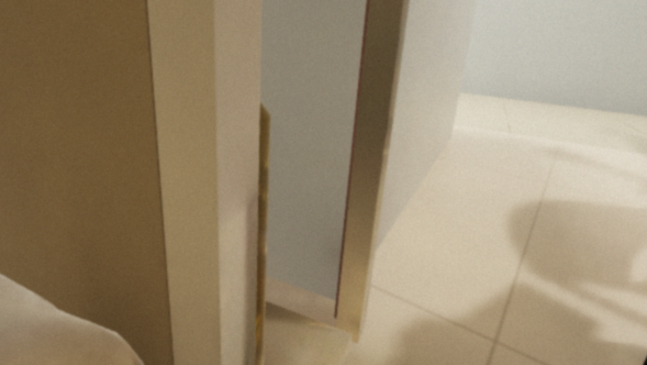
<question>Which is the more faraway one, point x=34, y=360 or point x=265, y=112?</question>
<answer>Point x=265, y=112 is the farther one.</answer>
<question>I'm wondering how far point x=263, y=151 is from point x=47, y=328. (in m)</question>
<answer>Looks like 0.132 m.</answer>
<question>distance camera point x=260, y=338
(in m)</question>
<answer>0.271 m.</answer>
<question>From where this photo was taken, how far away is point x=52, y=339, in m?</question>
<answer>Somewhere near 0.101 m.</answer>
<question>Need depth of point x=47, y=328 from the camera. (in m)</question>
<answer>Looks like 0.105 m.</answer>
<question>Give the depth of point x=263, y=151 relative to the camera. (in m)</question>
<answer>It's roughly 0.217 m from the lens.</answer>
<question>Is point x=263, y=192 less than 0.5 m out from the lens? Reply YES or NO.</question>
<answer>YES</answer>
